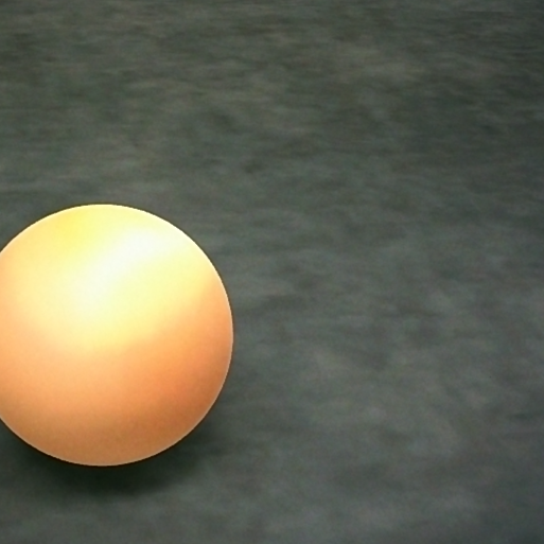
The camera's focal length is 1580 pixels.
<question>Find the distance between the ball near 95,308 and the camera.
A: 34.7 centimetres B: 66.0 centimetres C: 18.3 centimetres D: 125.4 centimetres</question>
<answer>A</answer>
<question>How far is it from the ball near 95,308 over to the spot at 118,327 in cm?</question>
<answer>0.6 centimetres</answer>
<question>Depth reading at the spot at 118,327?
A: 16.5 centimetres B: 73.2 centimetres C: 7.8 centimetres D: 34.7 centimetres</question>
<answer>D</answer>
<question>what is distance of the spot at 196,318 to the camera
A: 7.6 centimetres B: 35.8 centimetres C: 16.5 centimetres</question>
<answer>B</answer>
<question>Depth estimate for the spot at 140,311, please.
A: 20.3 centimetres B: 34.9 centimetres</question>
<answer>B</answer>
